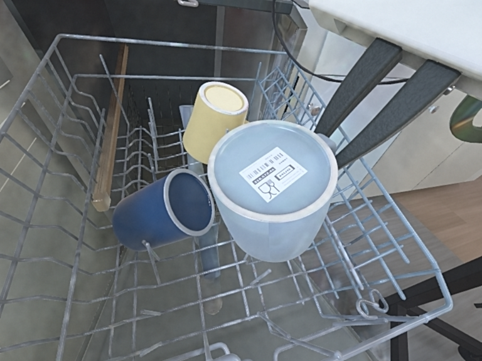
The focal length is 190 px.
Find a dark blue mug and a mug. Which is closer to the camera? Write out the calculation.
Dark blue mug: pixel (142, 213), depth ≈ 21.1 cm
Mug: pixel (280, 215), depth ≈ 9.3 cm
Compare the depths: 9.3 < 21.1
Answer: mug
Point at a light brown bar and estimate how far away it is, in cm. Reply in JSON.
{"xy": [101, 190], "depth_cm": 29.1}
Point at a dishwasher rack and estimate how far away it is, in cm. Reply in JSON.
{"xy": [206, 271], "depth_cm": 26.4}
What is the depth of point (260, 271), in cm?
45.7
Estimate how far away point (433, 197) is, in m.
1.31
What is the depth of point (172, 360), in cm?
17.5
